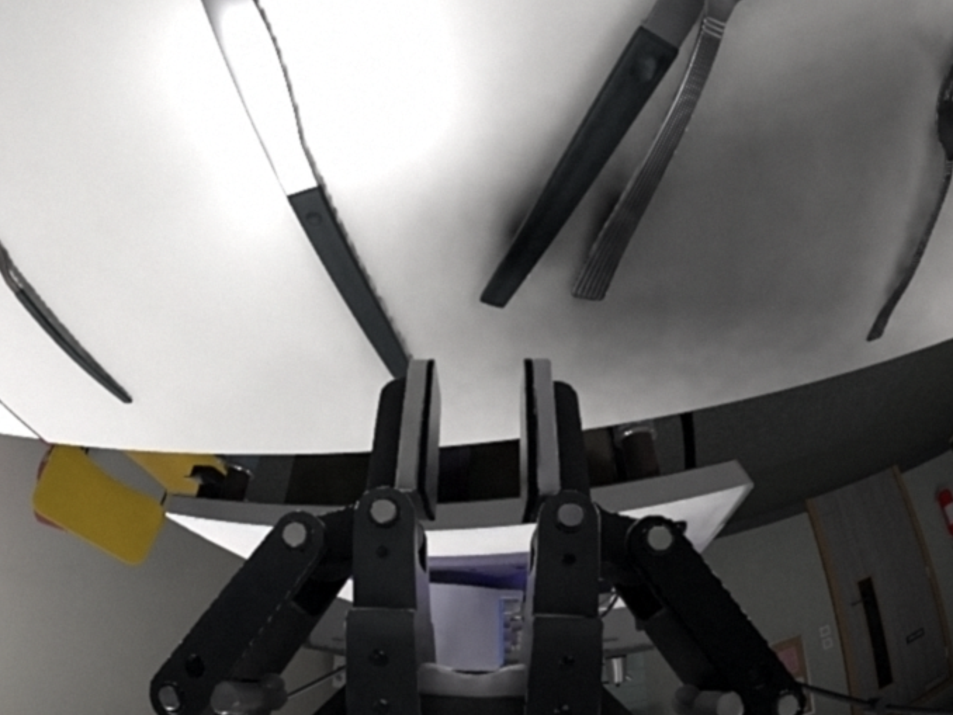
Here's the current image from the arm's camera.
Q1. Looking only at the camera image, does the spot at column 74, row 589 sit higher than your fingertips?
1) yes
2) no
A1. 2) no

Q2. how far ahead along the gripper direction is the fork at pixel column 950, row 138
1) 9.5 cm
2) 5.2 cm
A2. 2) 5.2 cm

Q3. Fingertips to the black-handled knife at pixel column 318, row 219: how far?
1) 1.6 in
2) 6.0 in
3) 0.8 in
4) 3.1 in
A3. 4) 3.1 in

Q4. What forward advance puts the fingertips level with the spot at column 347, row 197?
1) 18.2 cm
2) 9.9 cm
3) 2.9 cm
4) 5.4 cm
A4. 4) 5.4 cm

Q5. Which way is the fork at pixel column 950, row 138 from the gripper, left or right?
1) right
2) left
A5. 1) right

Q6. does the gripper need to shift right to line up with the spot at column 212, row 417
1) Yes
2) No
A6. 2) No

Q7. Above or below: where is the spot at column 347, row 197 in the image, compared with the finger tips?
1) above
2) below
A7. 1) above

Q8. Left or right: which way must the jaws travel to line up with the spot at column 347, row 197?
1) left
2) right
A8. 1) left

